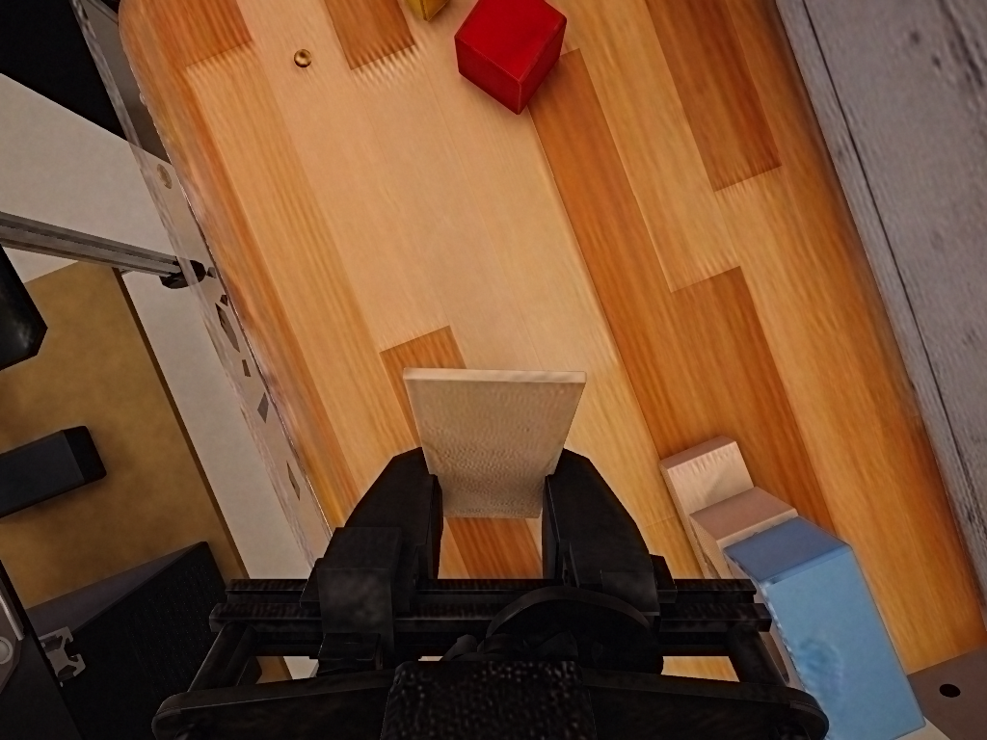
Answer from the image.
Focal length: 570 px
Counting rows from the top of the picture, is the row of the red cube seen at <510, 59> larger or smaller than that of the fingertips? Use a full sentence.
The row number is smaller for the red cube seen at <510, 59>.
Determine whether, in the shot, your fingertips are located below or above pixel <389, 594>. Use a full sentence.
The fingertips appear above pixel <389, 594> in the shot.
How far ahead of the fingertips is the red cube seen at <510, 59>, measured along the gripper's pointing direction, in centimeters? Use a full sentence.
The gripper's remaining advance to be level with the red cube seen at <510, 59> is 10.3 centimeters.
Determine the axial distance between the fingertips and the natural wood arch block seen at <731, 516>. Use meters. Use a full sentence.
Along the gripper's pointing direction, the natural wood arch block seen at <731, 516> lies ahead of the fingertips by 0.047 meters.
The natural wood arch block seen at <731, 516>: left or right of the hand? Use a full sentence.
Relative to my fingers, the natural wood arch block seen at <731, 516> is on my right.
